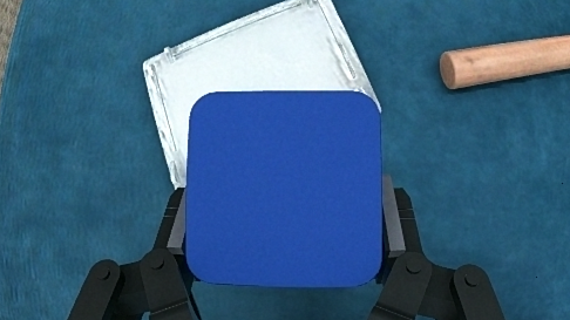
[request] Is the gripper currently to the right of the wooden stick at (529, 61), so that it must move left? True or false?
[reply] false
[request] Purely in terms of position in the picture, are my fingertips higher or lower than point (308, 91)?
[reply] In the picture, the fingertips appear lower than point (308, 91).
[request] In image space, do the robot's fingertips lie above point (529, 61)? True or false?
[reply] False.
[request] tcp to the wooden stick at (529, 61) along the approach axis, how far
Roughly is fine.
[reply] Around 11cm to go.
